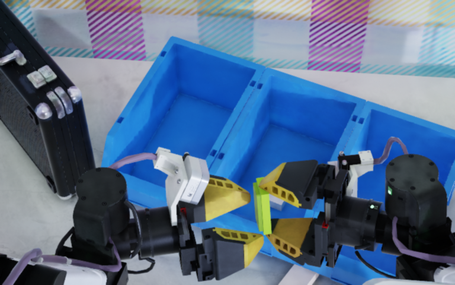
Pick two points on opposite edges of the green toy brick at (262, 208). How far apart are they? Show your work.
Physical span ≈ 7.1 cm
Endpoints: (260, 177), (264, 235)
Span in the image = √((264 - 260)² + (235 - 177)²) = 58 px
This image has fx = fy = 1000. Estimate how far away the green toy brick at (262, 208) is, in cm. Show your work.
Depth = focal length · physical span / span in the image = 1000 · 7.1 / 58 = 122.4 cm
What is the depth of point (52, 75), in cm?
128.6
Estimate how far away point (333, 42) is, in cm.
156.7
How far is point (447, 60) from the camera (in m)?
1.580
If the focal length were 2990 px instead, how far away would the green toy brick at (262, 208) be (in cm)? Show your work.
Depth = focal length · physical span / span in the image = 2990 · 7.1 / 58 = 366.0 cm
